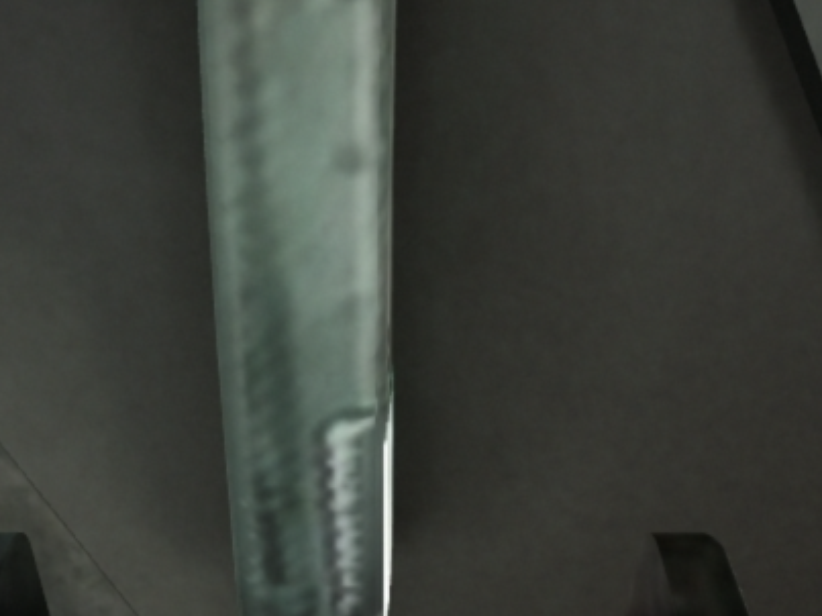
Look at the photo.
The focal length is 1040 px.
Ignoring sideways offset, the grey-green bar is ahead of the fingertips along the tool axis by 1.6in.
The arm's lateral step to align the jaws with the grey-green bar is 0.3in to the left.
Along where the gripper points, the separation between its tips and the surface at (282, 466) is 1.5in.
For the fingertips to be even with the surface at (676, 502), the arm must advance 2.8in.
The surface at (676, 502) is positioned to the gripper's right.
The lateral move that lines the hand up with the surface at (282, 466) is 0.3in to the left.
